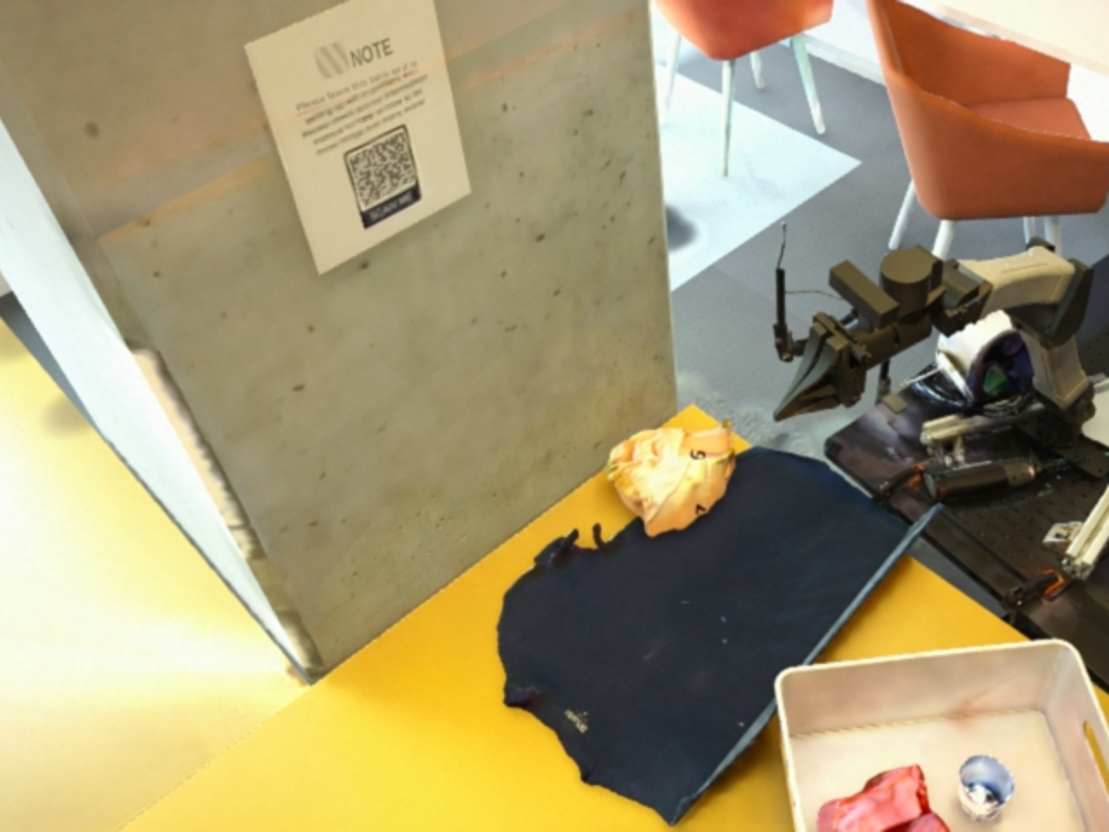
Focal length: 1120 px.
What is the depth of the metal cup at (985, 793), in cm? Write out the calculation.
Physical size ≈ 8.0 cm
Edge pixels: (985, 755), (985, 821)
Size in the image = 821 - 755 = 66 px
Distance from the camera = focal length × physical size / size in the image = 1120 × 8.0 / 66 = 135.8 cm
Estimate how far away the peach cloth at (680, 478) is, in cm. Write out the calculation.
Physical size ≈ 18.8 cm
Edge pixels: (616, 488), (732, 470)
Size in the image = √((732 - 616)² + (488 - 470)²) = 117 px
Distance from the camera = focal length × physical size / size in the image = 1120 × 18.8 / 117 = 180.0 cm
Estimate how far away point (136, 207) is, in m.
1.086
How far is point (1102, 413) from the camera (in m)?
1.821
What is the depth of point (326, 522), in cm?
149.4
